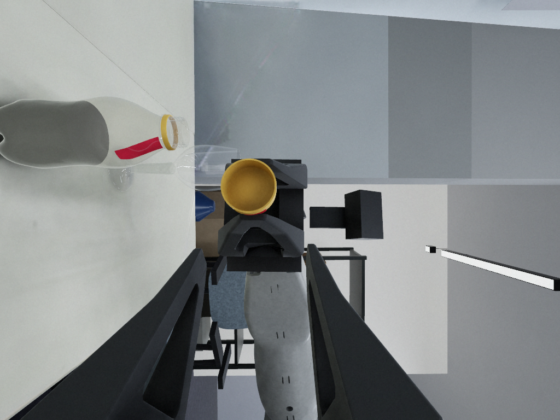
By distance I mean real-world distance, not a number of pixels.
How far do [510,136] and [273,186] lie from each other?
1.178 metres

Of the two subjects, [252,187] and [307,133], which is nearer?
[252,187]

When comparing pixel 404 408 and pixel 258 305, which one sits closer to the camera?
pixel 404 408

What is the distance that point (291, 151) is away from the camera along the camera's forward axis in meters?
0.890

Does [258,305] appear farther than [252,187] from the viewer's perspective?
Yes

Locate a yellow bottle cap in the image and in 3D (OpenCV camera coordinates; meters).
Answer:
(254, 186), at (-0.015, -0.013, 0.160)

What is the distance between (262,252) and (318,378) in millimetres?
120

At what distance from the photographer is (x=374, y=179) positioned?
0.982m

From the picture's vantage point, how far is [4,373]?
0.240 metres

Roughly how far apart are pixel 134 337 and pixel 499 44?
134.5 cm

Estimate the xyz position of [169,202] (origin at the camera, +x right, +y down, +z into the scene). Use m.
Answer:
(-0.239, -0.017, 0.604)

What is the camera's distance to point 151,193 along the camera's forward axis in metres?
0.519

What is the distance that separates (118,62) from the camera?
1.361ft

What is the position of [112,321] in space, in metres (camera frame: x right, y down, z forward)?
(-0.237, 0.157, 0.396)

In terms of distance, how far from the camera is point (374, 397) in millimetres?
63

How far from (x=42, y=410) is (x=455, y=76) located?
1.210 metres

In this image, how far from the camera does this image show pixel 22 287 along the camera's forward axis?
25.8 cm

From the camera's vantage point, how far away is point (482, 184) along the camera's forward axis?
1.213 meters
